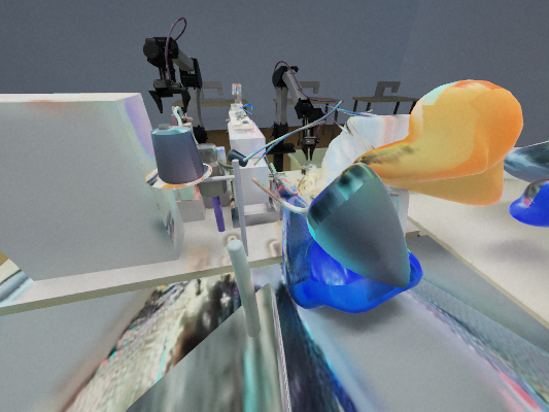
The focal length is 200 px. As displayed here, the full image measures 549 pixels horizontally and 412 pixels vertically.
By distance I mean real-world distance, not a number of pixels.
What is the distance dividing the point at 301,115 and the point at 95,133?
81.8 cm

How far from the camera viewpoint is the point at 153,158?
18.89 inches

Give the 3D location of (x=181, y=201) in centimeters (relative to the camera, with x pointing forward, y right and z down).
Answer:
(65.9, -30.5, -1.7)

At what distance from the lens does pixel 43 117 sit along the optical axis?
338mm

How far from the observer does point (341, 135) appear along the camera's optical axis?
2.490 ft

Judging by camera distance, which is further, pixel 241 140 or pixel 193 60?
pixel 193 60

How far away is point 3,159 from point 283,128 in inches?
42.25

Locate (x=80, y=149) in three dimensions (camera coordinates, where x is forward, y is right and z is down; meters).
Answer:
(0.374, -0.360, -0.105)

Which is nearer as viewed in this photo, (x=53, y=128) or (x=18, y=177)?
(x=53, y=128)

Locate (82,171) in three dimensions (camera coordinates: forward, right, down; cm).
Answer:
(39.5, -37.6, -6.9)

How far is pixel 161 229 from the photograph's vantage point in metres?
0.502

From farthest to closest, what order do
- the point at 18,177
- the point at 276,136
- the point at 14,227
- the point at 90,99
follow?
1. the point at 276,136
2. the point at 14,227
3. the point at 18,177
4. the point at 90,99

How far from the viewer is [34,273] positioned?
1.643 feet

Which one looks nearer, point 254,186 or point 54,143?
point 54,143

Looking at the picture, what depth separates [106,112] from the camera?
0.351 metres

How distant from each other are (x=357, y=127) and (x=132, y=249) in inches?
31.50

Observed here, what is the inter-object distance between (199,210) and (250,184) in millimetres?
207

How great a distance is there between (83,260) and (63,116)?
353mm

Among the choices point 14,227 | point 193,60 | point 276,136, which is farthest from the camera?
point 276,136

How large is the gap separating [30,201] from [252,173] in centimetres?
48.7

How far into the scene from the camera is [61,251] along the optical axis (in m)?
0.482

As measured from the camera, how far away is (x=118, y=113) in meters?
0.355

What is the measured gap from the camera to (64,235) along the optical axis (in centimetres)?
46.1
